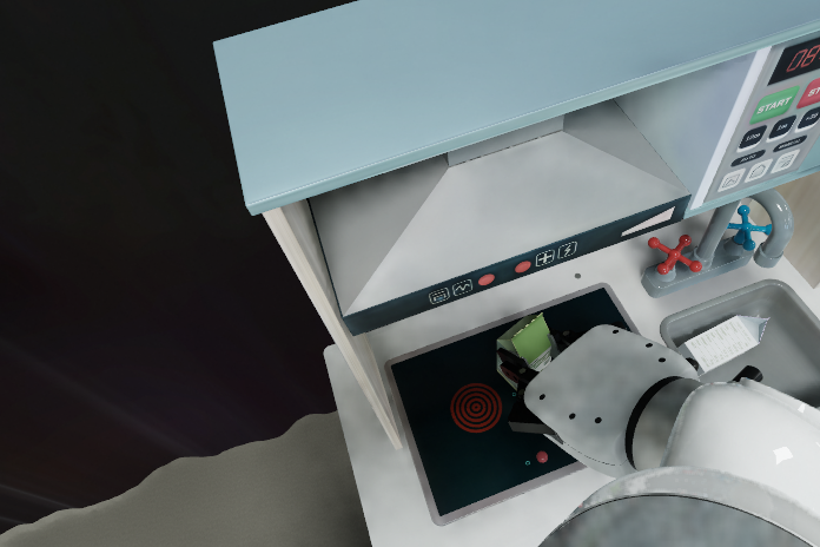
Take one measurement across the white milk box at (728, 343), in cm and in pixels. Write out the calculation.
True span ≈ 3.9 cm
Edge pixels: (719, 324), (736, 357)
Span in pixels = √((736 - 719)² + (357 - 324)²) = 37 px
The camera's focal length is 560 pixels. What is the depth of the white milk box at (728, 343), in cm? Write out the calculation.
Distance from the camera = focal length · true span / span in pixels = 560 · 3.9 / 37 = 59.0 cm
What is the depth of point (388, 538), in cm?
52.2
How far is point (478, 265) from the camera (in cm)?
35.4
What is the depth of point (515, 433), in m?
0.562
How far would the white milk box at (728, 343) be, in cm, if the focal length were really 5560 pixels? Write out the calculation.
Distance from the camera = focal length · true span / span in pixels = 5560 · 3.9 / 37 = 586.1 cm
